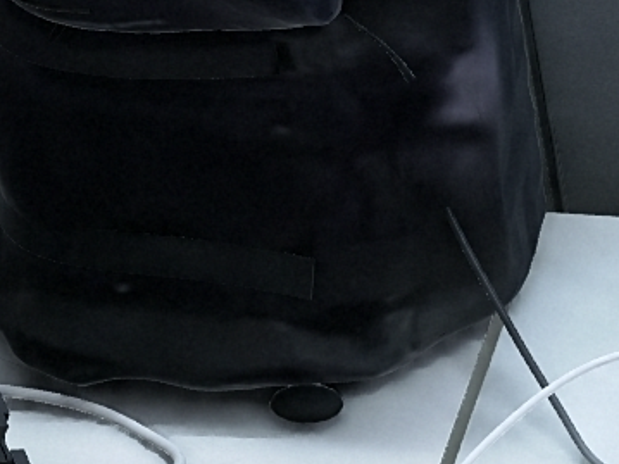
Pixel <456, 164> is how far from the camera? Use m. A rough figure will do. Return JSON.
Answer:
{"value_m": 2.8}
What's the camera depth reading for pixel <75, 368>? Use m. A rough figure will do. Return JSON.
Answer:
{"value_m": 2.9}
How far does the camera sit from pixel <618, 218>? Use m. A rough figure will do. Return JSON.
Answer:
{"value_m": 3.0}
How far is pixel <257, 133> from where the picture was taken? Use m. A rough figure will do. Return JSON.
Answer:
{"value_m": 2.8}
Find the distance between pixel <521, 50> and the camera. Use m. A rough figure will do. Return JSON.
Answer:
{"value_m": 2.9}
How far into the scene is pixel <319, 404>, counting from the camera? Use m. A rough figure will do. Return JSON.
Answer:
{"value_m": 2.9}
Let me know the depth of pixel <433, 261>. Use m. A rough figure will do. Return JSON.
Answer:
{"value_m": 2.9}
